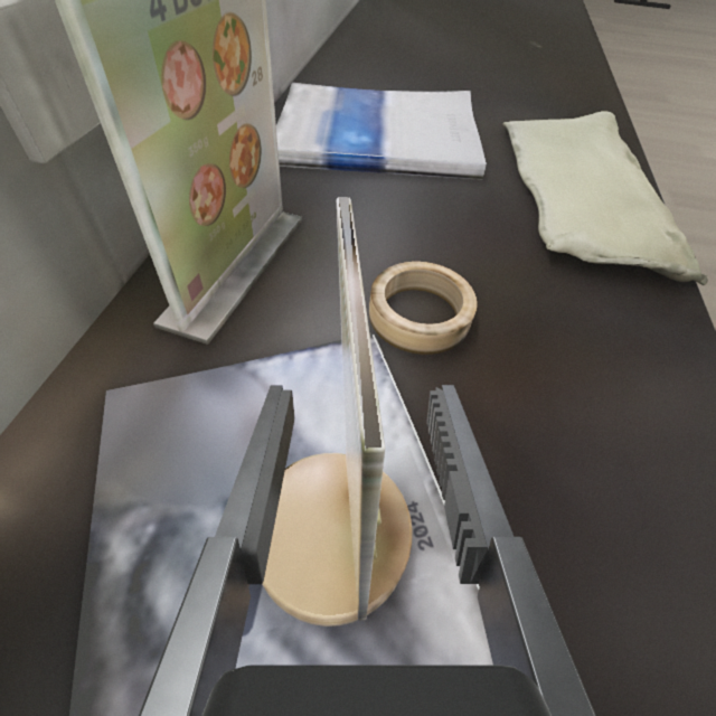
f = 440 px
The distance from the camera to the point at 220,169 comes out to 391 mm.
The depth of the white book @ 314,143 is 618 mm.
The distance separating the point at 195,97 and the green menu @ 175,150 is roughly 43 mm.
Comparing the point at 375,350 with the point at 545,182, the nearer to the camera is the point at 375,350.
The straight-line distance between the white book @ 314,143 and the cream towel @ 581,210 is 367 mm.
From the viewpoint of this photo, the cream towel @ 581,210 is 571 mm away.
